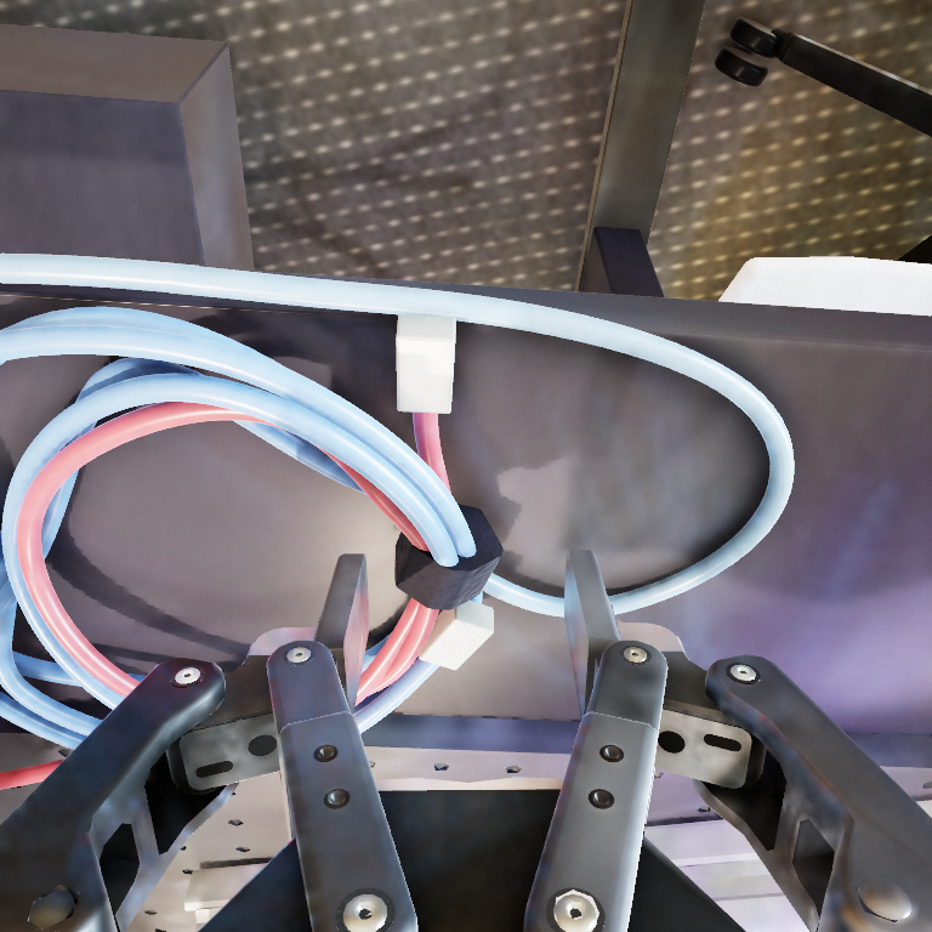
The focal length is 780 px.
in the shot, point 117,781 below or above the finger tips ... Below
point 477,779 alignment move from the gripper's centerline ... 0.4 centimetres to the right, 11.2 centimetres down
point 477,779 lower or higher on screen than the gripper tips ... Lower
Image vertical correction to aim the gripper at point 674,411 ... Up
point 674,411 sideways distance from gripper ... 4.8 centimetres to the right
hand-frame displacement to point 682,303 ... 4.9 centimetres to the right, 6.5 centimetres up, 1.4 centimetres forward
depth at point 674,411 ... 18.4 centimetres
